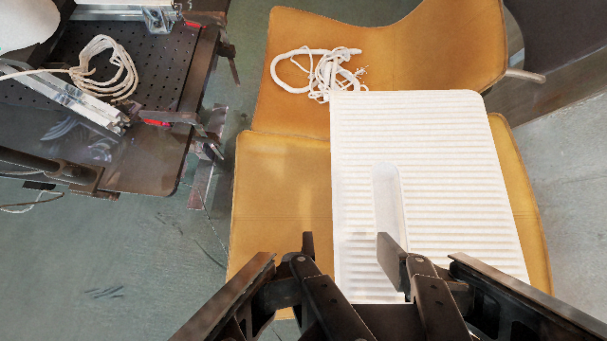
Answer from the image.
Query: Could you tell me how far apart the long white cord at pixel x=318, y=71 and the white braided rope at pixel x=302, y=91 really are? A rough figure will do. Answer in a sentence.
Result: From the long white cord at pixel x=318, y=71 to the white braided rope at pixel x=302, y=91 it is 3 in.
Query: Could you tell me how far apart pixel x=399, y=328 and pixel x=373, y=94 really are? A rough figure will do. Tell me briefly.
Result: From pixel x=399, y=328 to pixel x=373, y=94 it is 8 in.
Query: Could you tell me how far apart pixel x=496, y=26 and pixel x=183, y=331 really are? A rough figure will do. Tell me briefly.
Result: From pixel x=496, y=26 to pixel x=183, y=331 it is 25 in.
